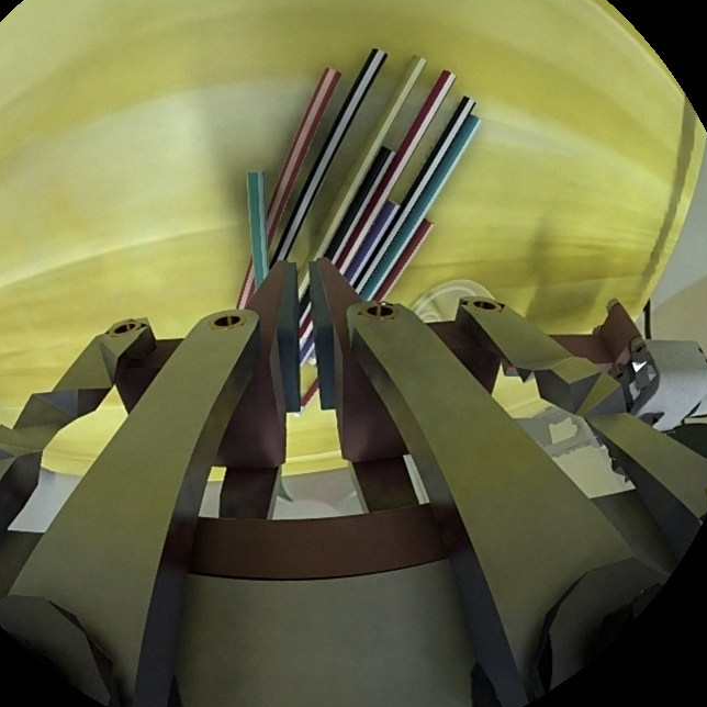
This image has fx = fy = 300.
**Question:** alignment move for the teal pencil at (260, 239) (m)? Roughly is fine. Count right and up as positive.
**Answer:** -0.02, 0.01

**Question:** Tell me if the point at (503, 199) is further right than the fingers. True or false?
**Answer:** True

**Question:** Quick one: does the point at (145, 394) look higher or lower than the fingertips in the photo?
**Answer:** Lower

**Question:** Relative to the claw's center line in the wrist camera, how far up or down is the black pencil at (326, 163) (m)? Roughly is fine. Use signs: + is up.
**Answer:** 0.05

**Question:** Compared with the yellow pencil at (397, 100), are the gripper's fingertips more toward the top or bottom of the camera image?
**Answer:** Bottom

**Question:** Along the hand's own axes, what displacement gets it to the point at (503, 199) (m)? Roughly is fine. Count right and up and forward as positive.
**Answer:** 0.12, 0.04, 0.05

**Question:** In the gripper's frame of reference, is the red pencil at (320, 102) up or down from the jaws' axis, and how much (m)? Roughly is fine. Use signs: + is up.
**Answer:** 0.07

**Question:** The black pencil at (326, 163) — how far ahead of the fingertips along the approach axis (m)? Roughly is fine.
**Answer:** 0.03

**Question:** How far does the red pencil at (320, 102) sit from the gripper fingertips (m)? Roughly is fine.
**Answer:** 0.08

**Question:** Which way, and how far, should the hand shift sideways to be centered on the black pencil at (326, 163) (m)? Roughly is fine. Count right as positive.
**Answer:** 0.01

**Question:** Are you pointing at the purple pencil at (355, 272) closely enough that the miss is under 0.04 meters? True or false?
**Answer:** True

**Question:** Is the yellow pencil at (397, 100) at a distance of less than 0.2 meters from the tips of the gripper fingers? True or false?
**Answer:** True

